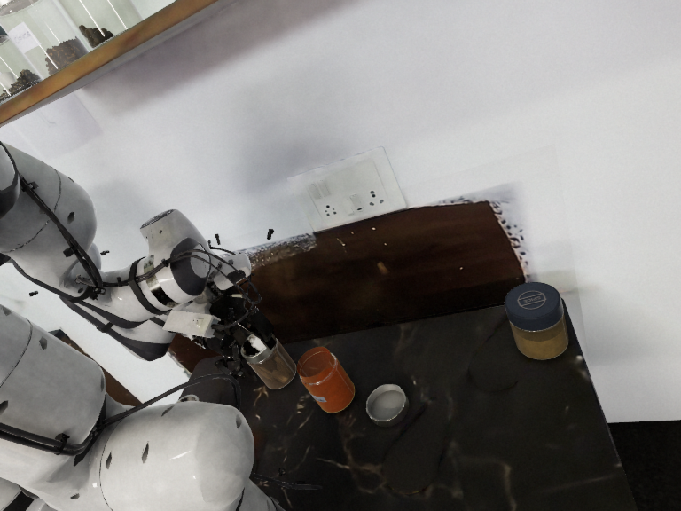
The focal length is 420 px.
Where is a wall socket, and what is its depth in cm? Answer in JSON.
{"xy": [326, 198], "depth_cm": 96.1}
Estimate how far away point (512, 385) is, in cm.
72.1
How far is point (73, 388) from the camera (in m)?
0.356
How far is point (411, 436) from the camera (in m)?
0.726
